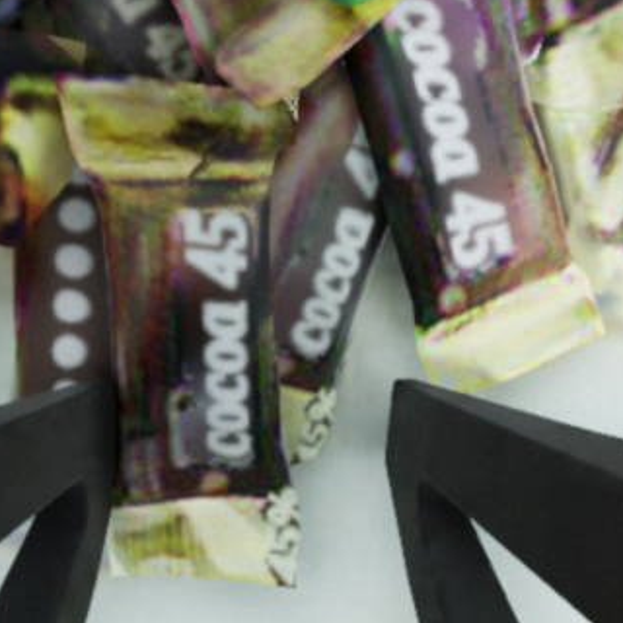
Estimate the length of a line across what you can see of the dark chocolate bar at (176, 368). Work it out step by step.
Actual size ~ 6.5 cm
Opposite edges: (175, 80), (177, 576)
Size in the image = sqrt((177 - 175)**2 + (576 - 80)**2) = 496 px
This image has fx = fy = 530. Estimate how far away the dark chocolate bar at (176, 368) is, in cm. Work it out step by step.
Depth = focal length * actual size / size in the image = 530 * 6.5 / 496 = 6.9 cm
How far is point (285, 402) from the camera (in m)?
0.076
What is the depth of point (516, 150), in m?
0.064
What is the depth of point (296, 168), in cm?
6.5
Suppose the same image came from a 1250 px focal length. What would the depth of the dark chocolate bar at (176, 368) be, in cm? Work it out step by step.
Depth = focal length * actual size / size in the image = 1250 * 6.5 / 496 = 16.4 cm
